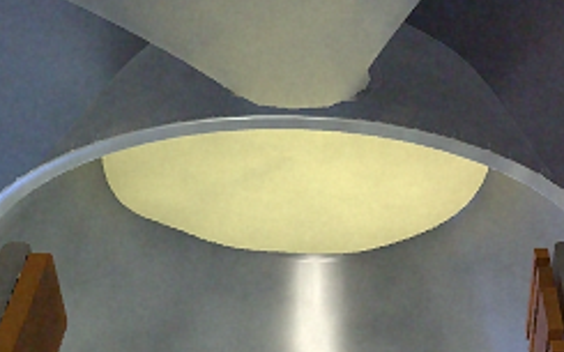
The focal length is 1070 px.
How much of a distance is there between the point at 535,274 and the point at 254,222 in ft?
0.73

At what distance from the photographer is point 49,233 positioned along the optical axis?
32.1cm

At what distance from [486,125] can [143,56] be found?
94 millimetres

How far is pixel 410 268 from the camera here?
0.37 metres

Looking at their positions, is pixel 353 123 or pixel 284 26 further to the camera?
pixel 353 123

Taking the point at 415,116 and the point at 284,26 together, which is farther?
the point at 415,116

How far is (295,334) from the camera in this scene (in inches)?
14.78

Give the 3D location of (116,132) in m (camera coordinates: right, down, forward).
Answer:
(-0.037, -0.010, 0.244)

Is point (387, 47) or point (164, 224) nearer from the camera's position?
point (387, 47)

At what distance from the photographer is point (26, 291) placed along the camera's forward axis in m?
0.15

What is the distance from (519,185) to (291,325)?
0.10m

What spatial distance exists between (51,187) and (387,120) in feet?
0.39

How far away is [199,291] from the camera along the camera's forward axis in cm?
37.1

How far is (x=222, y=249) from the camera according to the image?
37.7cm

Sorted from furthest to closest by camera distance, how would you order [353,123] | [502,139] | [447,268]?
1. [447,268]
2. [502,139]
3. [353,123]

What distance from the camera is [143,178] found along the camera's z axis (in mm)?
342

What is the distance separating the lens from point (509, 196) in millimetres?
331

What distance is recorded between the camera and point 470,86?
27.4 centimetres

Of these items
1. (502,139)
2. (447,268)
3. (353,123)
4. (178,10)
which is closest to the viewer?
(178,10)

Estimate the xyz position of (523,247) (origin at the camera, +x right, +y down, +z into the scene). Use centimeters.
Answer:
(7.5, 2.2, 32.9)

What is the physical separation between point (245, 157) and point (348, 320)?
0.08 m

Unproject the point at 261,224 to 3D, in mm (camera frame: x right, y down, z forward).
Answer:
(-7, 16, 366)

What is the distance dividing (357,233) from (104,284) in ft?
0.28
